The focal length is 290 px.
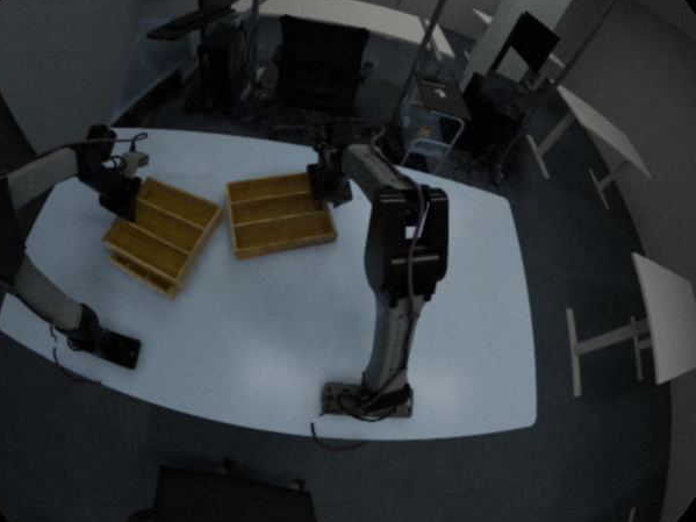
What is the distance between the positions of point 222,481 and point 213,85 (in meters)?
2.200

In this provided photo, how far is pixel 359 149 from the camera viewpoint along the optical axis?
1.469ft

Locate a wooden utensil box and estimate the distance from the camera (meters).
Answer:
[286, 201], 0.758 meters

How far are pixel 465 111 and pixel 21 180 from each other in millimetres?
1775

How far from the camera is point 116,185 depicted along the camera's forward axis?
1.605ft

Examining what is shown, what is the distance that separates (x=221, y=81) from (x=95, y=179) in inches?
64.91

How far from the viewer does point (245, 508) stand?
60.6 centimetres

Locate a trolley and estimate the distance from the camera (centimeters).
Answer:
(437, 105), 135.0 centimeters

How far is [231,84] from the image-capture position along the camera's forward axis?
5.515ft

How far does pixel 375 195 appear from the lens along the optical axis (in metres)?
0.326

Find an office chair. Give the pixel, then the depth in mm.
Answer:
[307,59], 1227 mm

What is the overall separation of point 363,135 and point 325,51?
0.619m

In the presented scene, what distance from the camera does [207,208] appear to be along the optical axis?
65.8 cm

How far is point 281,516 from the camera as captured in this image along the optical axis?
61.7 cm

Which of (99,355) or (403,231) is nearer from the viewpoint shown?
(403,231)

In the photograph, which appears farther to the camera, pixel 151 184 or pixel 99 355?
pixel 151 184

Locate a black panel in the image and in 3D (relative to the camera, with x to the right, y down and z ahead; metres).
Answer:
(535, 37), at (1.291, -1.512, 1.311)

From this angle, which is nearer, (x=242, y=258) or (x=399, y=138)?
(x=242, y=258)

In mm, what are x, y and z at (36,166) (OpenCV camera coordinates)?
(-462, -137, 243)

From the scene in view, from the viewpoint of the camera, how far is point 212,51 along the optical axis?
140.7 cm

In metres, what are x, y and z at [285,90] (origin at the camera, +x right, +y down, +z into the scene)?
(-0.337, -0.925, 1.386)
